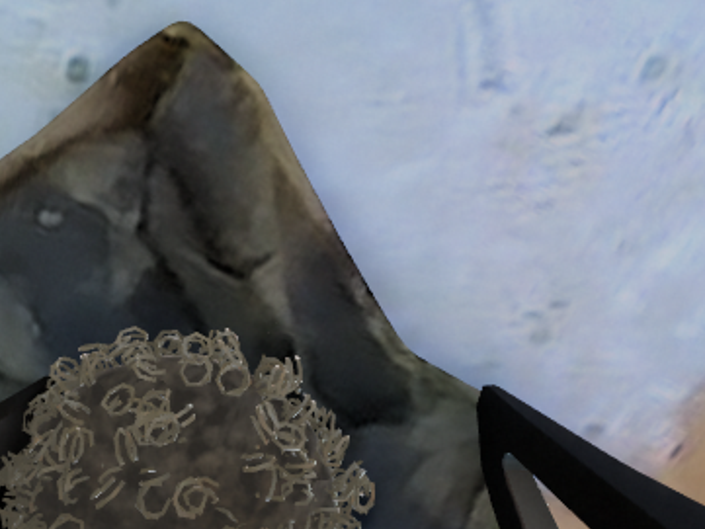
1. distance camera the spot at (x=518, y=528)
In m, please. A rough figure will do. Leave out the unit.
0.10
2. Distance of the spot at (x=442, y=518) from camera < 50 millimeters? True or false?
False.
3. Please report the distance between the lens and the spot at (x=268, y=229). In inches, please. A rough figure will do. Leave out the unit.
4
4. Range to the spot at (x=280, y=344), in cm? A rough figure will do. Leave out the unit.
10
